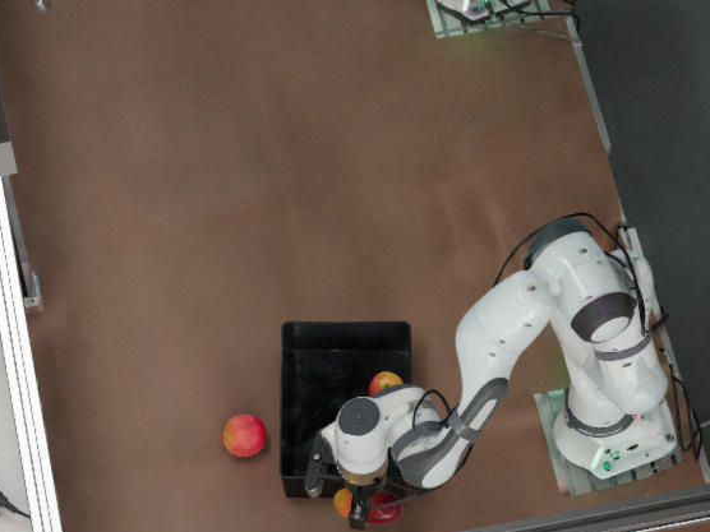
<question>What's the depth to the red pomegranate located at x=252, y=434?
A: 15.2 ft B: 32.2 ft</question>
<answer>A</answer>
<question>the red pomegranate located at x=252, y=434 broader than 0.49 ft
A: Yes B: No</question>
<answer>B</answer>
